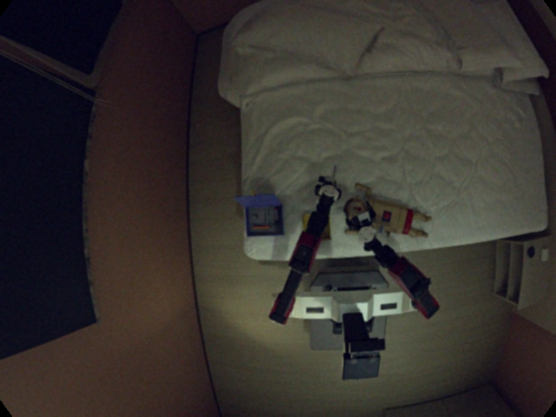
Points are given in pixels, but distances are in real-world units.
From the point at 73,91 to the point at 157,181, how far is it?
90.4 centimetres

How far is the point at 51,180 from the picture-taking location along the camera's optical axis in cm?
72.0

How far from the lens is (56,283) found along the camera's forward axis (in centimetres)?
69.1

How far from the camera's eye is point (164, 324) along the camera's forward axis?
1436mm

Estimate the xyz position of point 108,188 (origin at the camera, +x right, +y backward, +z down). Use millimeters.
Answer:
(-990, -1102, -119)

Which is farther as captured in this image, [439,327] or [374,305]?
[439,327]

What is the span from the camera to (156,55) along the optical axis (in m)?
1.44

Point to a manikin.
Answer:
[399,213]

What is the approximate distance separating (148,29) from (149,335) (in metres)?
2.32

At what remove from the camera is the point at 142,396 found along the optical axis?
100.9 centimetres

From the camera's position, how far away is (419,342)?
144.8cm

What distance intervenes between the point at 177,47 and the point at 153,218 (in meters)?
1.63

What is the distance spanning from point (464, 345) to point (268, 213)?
2.08 meters

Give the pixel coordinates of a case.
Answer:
(268, 204)

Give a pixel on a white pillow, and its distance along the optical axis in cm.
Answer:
[275,26], 101.0 cm

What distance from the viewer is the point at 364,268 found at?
56.59 inches

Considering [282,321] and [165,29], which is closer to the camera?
[282,321]

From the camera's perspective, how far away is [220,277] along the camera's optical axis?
185.2 centimetres

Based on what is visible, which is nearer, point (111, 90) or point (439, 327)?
point (111, 90)

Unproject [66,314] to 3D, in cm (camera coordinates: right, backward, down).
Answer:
(-102.1, -70.5, 51.4)
